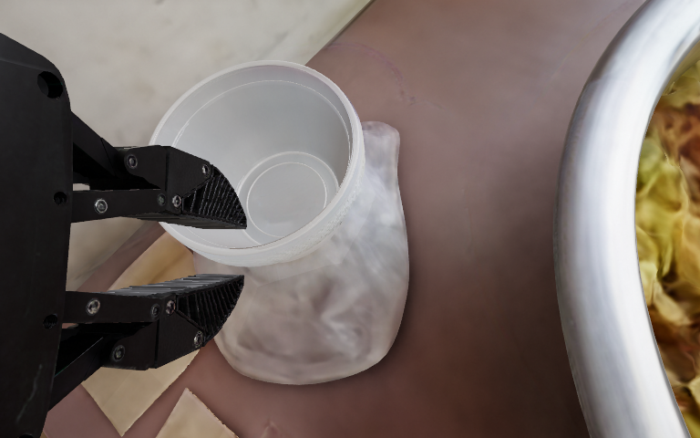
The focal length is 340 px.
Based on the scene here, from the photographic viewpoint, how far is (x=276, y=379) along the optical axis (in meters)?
0.26

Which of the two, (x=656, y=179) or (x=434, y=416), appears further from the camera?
(x=434, y=416)

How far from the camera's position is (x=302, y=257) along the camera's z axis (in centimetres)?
26.9

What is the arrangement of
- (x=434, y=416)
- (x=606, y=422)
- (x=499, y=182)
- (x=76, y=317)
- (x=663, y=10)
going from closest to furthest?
(x=76, y=317)
(x=606, y=422)
(x=663, y=10)
(x=434, y=416)
(x=499, y=182)

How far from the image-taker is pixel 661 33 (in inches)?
6.75

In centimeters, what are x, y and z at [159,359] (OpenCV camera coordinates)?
(-6.7, 4.9, 11.9)

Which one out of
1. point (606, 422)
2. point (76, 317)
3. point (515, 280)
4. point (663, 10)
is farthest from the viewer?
point (515, 280)

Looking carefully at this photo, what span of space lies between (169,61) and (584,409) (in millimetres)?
333

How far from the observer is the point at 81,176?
0.10m

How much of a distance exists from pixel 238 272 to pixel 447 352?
0.18m

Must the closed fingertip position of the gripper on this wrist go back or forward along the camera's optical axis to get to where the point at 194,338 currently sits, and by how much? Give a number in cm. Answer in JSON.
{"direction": "back", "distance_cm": 5.1}

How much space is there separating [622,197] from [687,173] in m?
0.10

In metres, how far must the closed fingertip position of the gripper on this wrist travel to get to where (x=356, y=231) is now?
0.12

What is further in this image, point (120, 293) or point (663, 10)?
point (663, 10)

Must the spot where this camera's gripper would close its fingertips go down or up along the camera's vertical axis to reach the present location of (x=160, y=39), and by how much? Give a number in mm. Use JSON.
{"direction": "up", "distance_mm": 153}

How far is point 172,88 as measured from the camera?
0.28 m

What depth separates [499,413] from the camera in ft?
0.82

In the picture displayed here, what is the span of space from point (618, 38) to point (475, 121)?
161mm

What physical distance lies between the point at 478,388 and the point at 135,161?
26.7 centimetres

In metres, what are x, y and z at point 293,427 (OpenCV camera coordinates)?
(-0.044, 0.161, 0.262)

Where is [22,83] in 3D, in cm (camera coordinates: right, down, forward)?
(-6.0, -2.5, 6.2)

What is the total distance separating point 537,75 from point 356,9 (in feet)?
0.71

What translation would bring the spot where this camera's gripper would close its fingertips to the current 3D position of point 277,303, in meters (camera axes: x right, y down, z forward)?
(0.014, 0.049, 0.078)

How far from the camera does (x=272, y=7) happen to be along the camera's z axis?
313 millimetres

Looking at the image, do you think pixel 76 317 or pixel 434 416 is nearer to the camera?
pixel 76 317

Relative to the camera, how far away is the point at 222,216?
0.534 ft

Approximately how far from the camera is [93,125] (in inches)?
9.92
